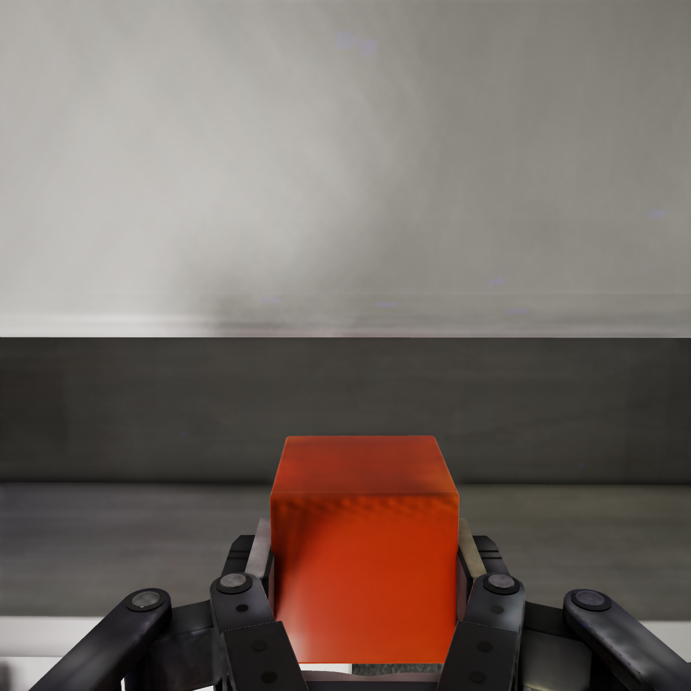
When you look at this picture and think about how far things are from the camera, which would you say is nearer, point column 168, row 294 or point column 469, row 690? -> Point column 469, row 690.
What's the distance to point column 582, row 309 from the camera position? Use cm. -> 16.2 centimetres.
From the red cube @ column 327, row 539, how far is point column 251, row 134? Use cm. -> 10.3 centimetres.
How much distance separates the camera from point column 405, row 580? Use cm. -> 17.7 centimetres.
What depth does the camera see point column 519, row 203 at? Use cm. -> 15.8 centimetres.
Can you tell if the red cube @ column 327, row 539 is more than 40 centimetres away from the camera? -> No.
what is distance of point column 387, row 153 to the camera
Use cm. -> 15.6 centimetres.
